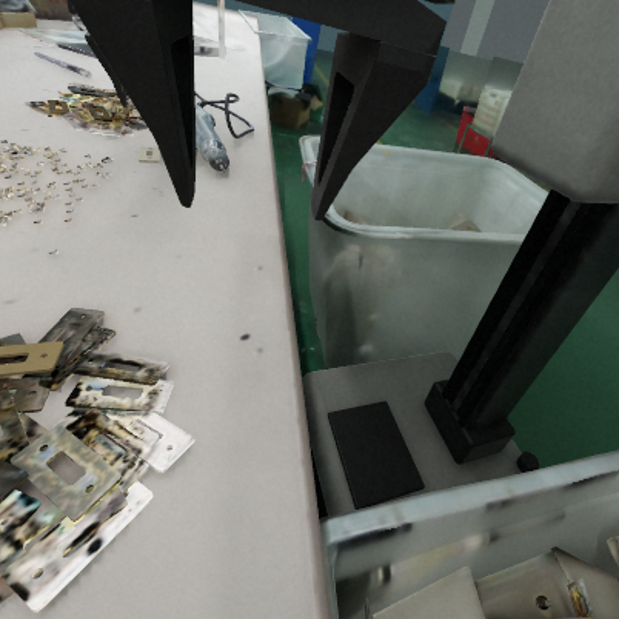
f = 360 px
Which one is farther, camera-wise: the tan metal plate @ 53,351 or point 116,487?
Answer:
The tan metal plate @ 53,351.
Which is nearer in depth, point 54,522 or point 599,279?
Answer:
Point 54,522.
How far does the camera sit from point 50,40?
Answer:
90.5 cm.
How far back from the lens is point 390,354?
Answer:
112.9 cm.
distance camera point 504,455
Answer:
79.9 cm.
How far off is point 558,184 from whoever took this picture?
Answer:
33.9 cm.
